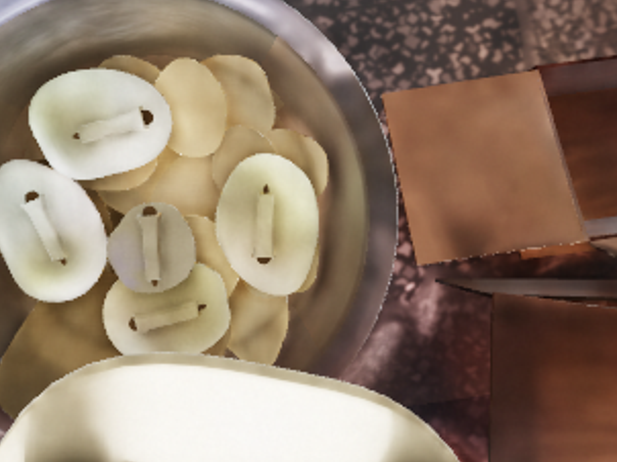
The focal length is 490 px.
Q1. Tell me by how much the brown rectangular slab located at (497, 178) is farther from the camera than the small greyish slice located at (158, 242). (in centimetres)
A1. 15.5cm.

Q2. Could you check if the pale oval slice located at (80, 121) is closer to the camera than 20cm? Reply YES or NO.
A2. NO

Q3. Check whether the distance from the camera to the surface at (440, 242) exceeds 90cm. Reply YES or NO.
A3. NO

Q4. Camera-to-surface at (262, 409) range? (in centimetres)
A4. Roughly 7.7cm.

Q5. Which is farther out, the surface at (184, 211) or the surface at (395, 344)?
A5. The surface at (395, 344) is further away.

